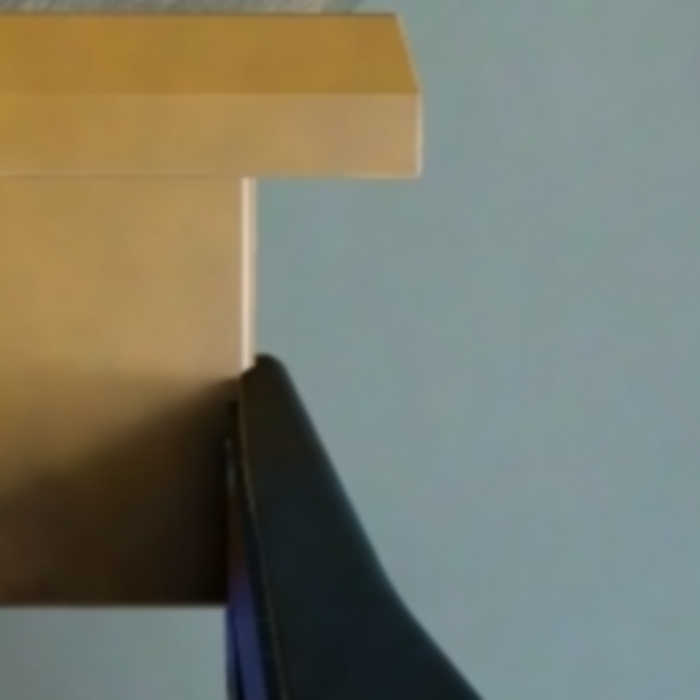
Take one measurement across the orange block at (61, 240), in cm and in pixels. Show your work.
Actual size ≈ 4.4 cm
Opposite edges: (61, 13), (61, 608)
Apparent size = 608 − 13 = 595 px
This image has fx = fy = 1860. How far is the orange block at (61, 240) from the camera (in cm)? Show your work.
Depth = focal length × actual size / apparent size = 1860 × 4.4 / 595 = 13.8 cm
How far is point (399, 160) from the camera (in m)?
0.135
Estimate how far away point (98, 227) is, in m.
0.135
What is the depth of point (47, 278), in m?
0.135
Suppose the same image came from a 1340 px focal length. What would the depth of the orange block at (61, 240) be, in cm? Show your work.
Depth = focal length × actual size / apparent size = 1340 × 4.4 / 595 = 9.9 cm
